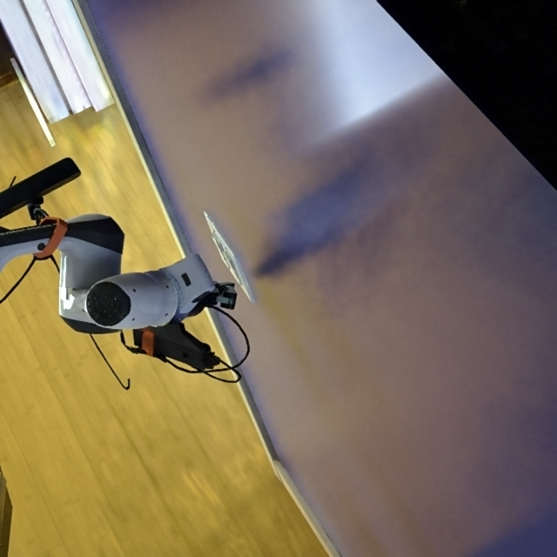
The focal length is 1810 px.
the spot at (224, 54) distance to camera: 2.13m
the spot at (106, 75) depth from viewpoint: 3.27m
sensor-to-spot at (391, 453) distance: 2.50m
depth reading for the switch plate @ (224, 243): 3.00m
range to the spot at (241, 414): 4.36m
measured distance the switch plate @ (224, 243) to the spot at (391, 453): 0.63m
the spot at (58, 390) z distance from camera: 4.56m
viewer distance to the spot at (168, 231): 4.85m
